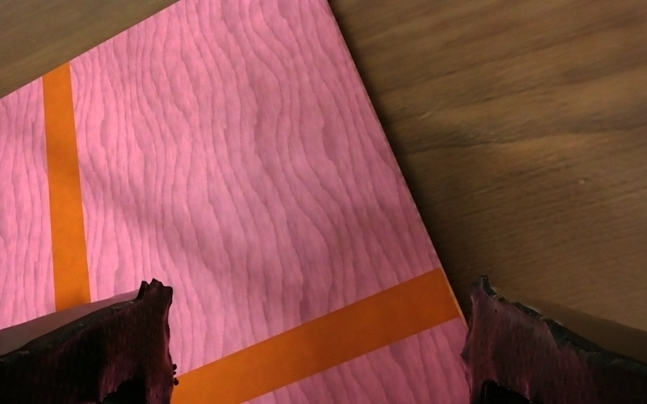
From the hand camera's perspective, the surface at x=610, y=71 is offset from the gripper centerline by 1.9cm up.
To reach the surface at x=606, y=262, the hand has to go right.
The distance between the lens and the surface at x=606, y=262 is 15.9cm.
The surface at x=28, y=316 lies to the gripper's left.
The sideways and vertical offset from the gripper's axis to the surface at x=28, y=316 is 9.8cm to the left and 6.0cm down.
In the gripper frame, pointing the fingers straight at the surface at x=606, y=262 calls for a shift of 7.8cm to the right and 2.6cm down.
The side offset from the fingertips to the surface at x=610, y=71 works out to 9.0cm to the right.
